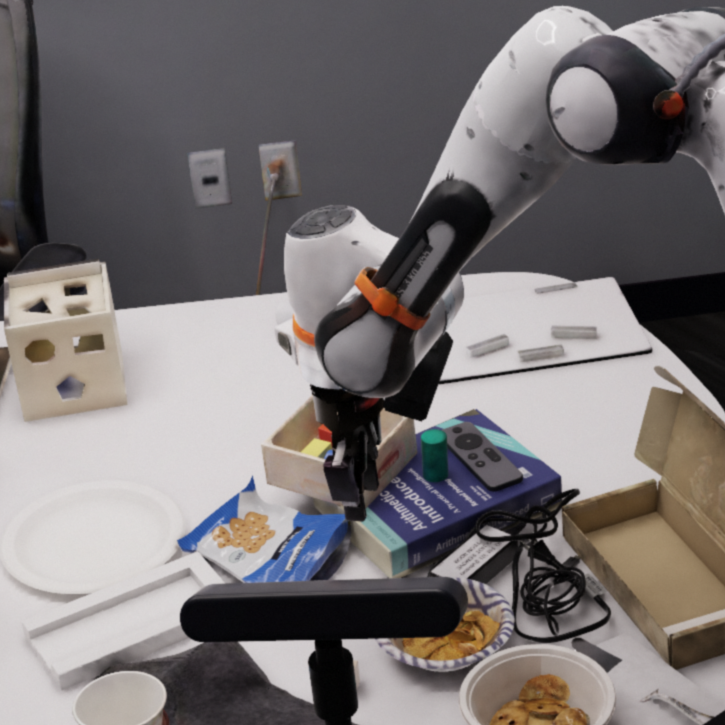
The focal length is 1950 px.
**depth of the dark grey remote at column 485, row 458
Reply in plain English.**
The camera is 2.31 meters from the dark grey remote at column 485, row 458.

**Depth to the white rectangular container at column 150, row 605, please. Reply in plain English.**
Maybe 2.19 meters.

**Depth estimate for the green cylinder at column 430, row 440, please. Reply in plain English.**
Roughly 2.27 meters.

